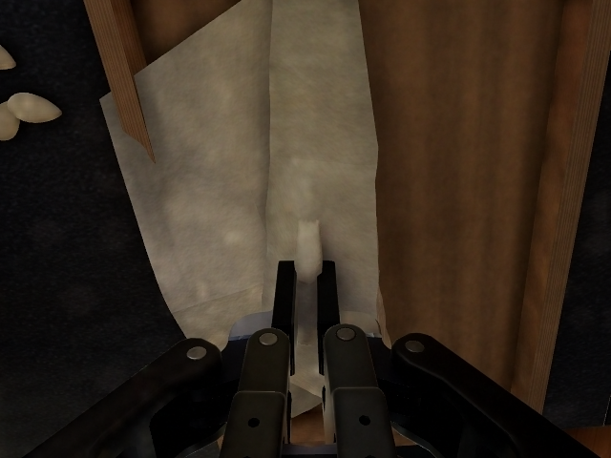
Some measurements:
Right or left: which way to slide the gripper toward the wooden tray seen at (580, 66)?
right
Estimate the vertical offset, in the gripper frame, from the end-effector axis to the wooden tray seen at (580, 66). Don't use digits.
eight centimetres up
